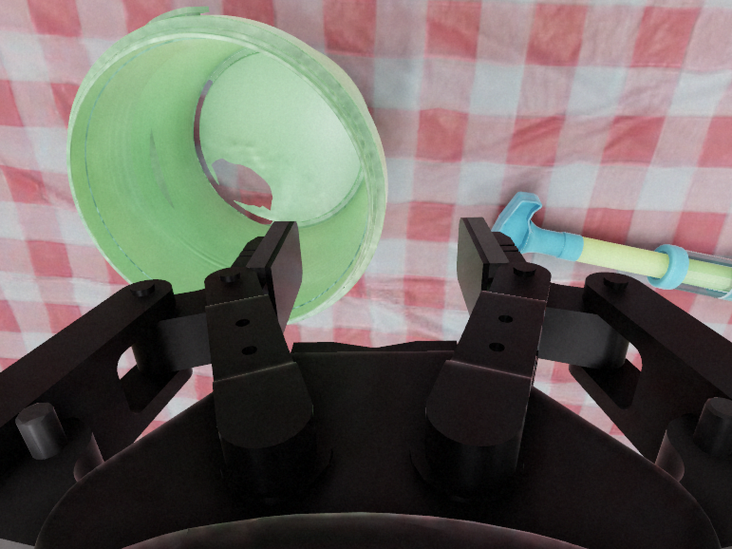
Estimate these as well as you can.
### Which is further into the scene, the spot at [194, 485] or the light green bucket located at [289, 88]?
I'd go with the light green bucket located at [289, 88].

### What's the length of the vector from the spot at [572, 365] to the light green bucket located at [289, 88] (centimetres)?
About 25.4 centimetres, straight-line.

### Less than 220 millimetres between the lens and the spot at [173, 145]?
No

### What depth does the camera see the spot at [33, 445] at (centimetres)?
Maybe 7.3 centimetres.

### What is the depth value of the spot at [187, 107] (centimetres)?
Looks like 30.2 centimetres.

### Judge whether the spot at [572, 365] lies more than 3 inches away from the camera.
Yes

